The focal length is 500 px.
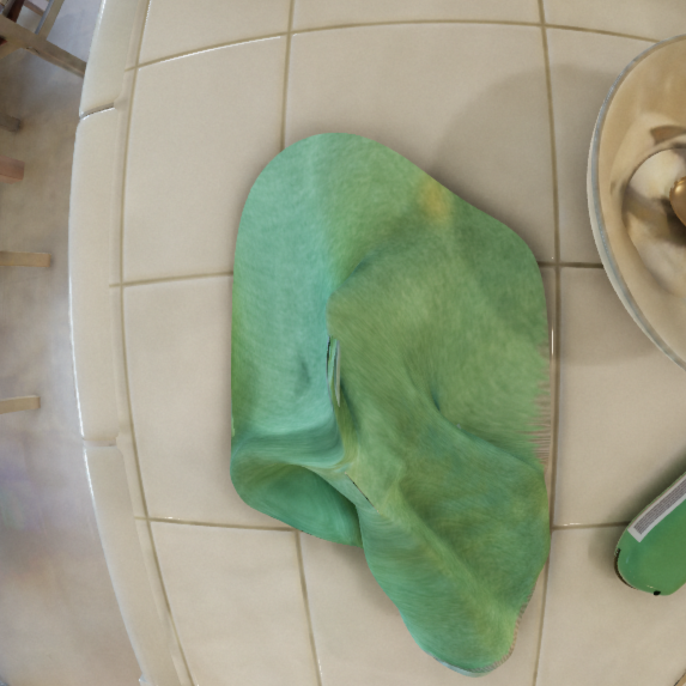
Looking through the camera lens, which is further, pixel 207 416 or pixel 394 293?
pixel 207 416

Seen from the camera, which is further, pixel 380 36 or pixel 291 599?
pixel 291 599

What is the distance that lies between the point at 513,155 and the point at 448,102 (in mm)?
34

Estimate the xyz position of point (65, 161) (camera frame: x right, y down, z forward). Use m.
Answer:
(-0.826, -0.544, 1.246)

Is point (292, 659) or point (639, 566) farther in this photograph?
point (292, 659)

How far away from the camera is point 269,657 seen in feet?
0.71

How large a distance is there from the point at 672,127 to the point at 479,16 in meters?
0.09

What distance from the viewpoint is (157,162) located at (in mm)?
209

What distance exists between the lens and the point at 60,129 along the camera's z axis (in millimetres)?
1246

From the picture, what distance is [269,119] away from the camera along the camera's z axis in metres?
0.20

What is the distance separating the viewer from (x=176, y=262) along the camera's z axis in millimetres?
209

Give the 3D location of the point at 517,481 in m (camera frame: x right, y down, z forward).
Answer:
(0.066, 0.052, 0.173)

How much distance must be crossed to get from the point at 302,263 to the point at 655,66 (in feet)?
0.47

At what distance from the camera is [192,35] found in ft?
0.67

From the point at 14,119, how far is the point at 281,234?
163.8 cm

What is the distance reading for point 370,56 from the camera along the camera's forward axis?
0.19m

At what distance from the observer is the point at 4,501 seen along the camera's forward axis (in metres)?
1.39
